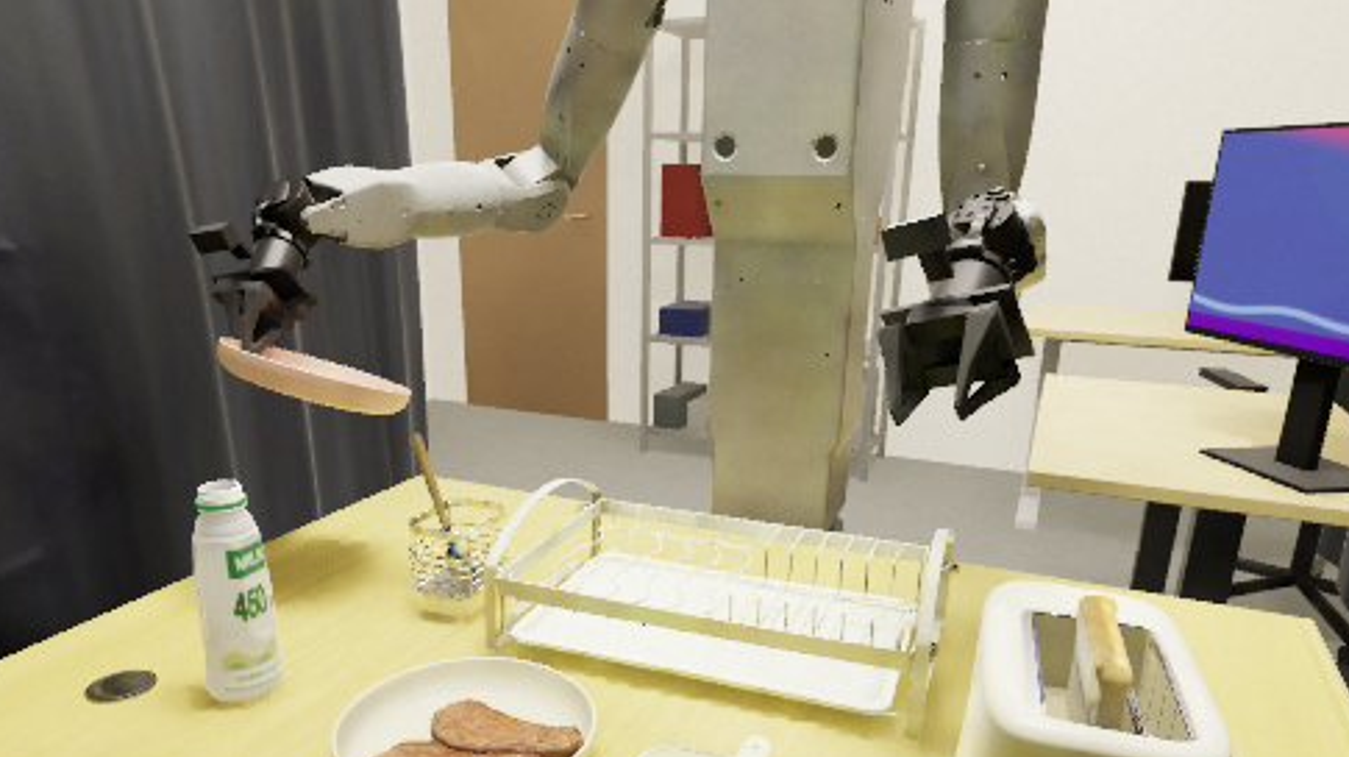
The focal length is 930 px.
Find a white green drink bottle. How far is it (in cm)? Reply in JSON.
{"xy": [248, 669], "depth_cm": 83.3}
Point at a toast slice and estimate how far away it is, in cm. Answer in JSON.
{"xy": [1094, 694], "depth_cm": 55.3}
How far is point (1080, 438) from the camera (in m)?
1.75
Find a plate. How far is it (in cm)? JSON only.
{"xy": [376, 713], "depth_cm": 80.4}
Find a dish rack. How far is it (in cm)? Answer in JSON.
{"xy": [927, 627], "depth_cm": 77.7}
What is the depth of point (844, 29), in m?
1.02
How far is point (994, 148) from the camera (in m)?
1.13
